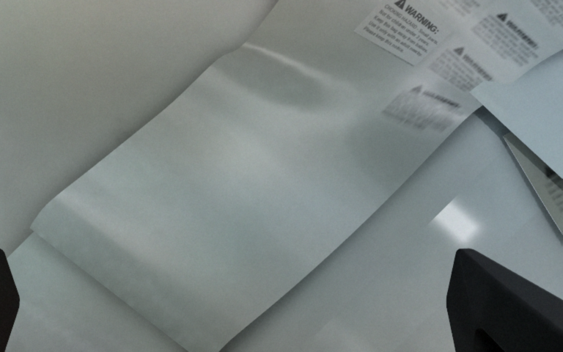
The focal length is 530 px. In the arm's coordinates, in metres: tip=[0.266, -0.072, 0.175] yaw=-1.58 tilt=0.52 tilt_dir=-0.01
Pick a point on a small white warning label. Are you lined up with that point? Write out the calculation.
Small white warning label: at (412, 35)
Where the gripper would land: (256, 222)
Gap right in the picture ≈ 0.060 m
Gap up in the picture ≈ 0.073 m
Picture right, in the arm's axes = (cos(yaw), sin(yaw)) = (cos(-1.58), sin(-1.58)) = (-0.009, -1.000)
Picture up, in the arm's axes = (-sin(yaw), cos(yaw)) = (1.000, -0.009)
Move = gap right × picture right + gap up × picture up = 0.060 × (-0.009, -1.000) + 0.073 × (1.000, -0.009) = (0.072, -0.061) m
New position = tip + move = (0.266, -0.072) + (0.072, -0.061) = (0.338, -0.133) m
Length of the move = √(0.072² + (-0.061)²) = 0.094 m
Lined up (within 0.02 m)? 0.094 ≥ 0.02, so no
